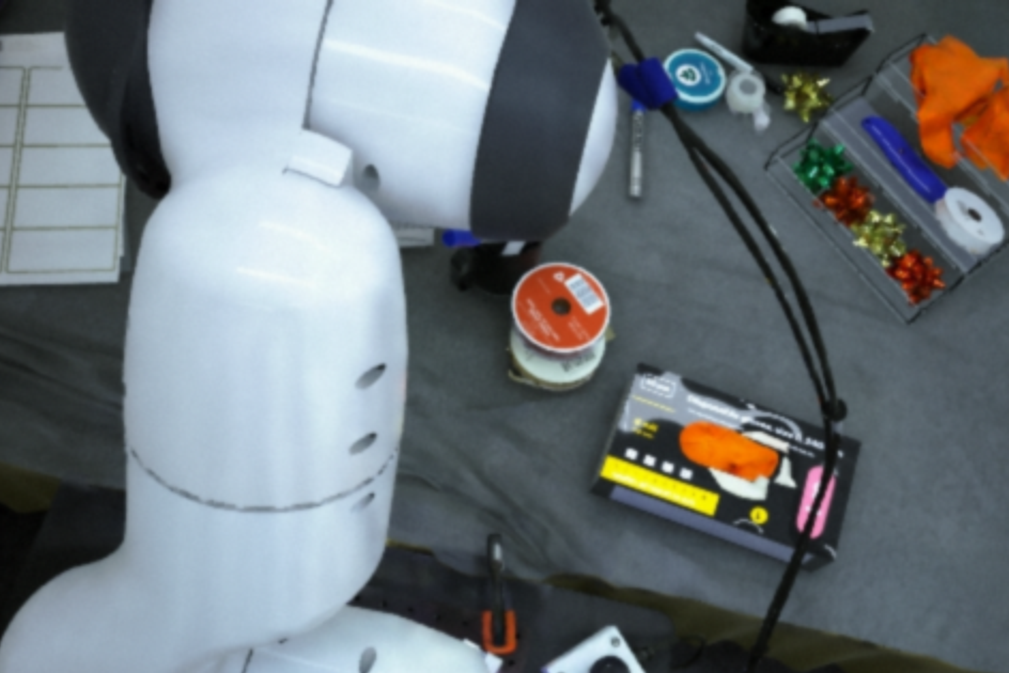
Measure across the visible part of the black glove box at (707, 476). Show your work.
True span ≈ 14.2 cm
Edges: (688, 529), (736, 397)
Span in pixels = √((736 − 688)² + (529 − 397)²) = 140 px
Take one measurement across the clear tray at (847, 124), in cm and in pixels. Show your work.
True span ≈ 26.3 cm
Edges: (844, 93), (993, 258)
Span in pixels = √((993 − 844)² + (258 − 93)²) = 222 px
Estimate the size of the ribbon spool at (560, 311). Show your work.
True span ≈ 10.3 cm
Edges: (560, 263), (560, 362)
Span in pixels = 362 − 263 = 99 px
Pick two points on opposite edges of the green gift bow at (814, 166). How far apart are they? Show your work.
True span ≈ 6.1 cm
Edges: (799, 179), (842, 145)
Span in pixels = √((842 − 799)² + (179 − 145)²) = 55 px
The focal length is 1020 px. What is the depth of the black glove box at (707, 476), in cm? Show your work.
Distance from the camera = focal length × true span / span in pixels = 1020 × 14.2 / 140 = 103.5 cm
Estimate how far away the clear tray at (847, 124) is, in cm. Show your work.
Distance from the camera = focal length × true span / span in pixels = 1020 × 26.3 / 222 = 120.8 cm
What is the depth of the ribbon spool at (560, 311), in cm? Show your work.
Distance from the camera = focal length × true span / span in pixels = 1020 × 10.3 / 99 = 106.1 cm
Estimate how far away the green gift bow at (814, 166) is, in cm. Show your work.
Distance from the camera = focal length × true span / span in pixels = 1020 × 6.1 / 55 = 113.1 cm
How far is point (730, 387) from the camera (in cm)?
110.4
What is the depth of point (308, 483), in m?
0.387
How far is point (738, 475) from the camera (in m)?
1.003
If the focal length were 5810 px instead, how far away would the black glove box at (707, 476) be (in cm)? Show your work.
Distance from the camera = focal length × true span / span in pixels = 5810 × 14.2 / 140 = 589.3 cm
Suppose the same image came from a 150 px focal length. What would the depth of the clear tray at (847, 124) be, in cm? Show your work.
Distance from the camera = focal length × true span / span in pixels = 150 × 26.3 / 222 = 17.8 cm
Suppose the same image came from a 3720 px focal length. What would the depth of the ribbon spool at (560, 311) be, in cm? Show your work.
Distance from the camera = focal length × true span / span in pixels = 3720 × 10.3 / 99 = 387.0 cm
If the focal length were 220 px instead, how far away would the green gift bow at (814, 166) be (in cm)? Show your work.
Distance from the camera = focal length × true span / span in pixels = 220 × 6.1 / 55 = 24.4 cm
